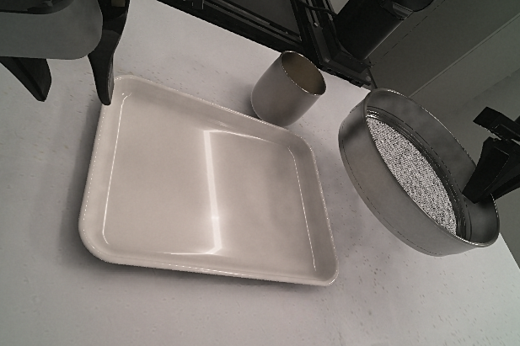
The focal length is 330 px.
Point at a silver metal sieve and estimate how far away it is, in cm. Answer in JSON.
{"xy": [381, 101], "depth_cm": 42.7}
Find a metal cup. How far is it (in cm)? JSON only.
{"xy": [294, 98], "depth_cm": 38.9}
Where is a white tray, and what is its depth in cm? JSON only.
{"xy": [207, 194], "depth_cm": 32.9}
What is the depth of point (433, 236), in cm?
31.6
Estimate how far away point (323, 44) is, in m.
0.61
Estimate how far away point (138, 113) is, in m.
0.34
